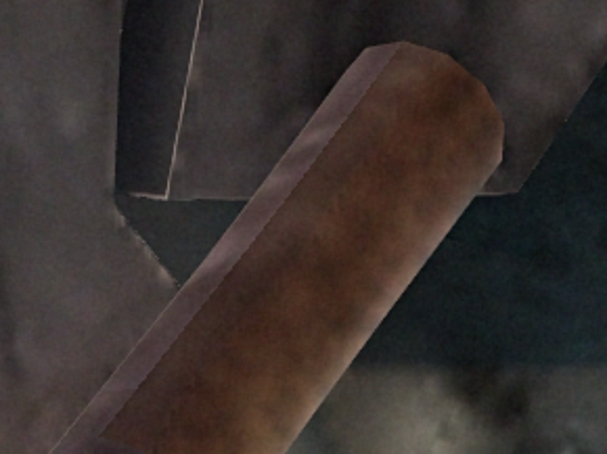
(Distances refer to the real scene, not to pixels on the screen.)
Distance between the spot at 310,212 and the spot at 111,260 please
That's roughly 5.0 cm.

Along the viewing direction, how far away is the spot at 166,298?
That's 49.5 cm.

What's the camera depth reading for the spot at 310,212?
45.3 cm or so.

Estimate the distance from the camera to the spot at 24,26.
48.6 cm, roughly.

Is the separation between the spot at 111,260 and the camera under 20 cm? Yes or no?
No

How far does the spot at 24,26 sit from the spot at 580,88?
Around 9.0 cm.

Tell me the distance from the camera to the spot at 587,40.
Looks like 51.2 cm.

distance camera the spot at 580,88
Around 51.2 cm.

